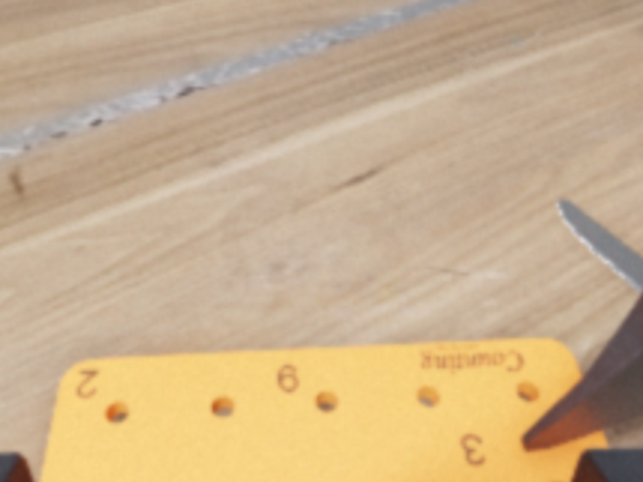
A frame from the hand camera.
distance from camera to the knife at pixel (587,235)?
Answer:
From the lens, the knife at pixel (587,235) is about 34.2 cm away.
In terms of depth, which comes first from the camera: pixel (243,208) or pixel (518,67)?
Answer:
Measured from the camera, the closer of pixel (243,208) and pixel (518,67) is pixel (243,208).
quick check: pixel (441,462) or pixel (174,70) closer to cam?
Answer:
Looking at pixel (441,462) and pixel (174,70), what sits nearer the lens is pixel (441,462).
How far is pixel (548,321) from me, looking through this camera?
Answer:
The picture puts pixel (548,321) at a depth of 30.9 cm.
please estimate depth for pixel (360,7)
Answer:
Looking through the camera, pixel (360,7) is about 48.1 cm away.
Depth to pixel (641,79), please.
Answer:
The depth at pixel (641,79) is 43.7 cm.
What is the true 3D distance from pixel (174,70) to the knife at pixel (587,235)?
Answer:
The vector from pixel (174,70) to the knife at pixel (587,235) has a length of 25.9 cm.
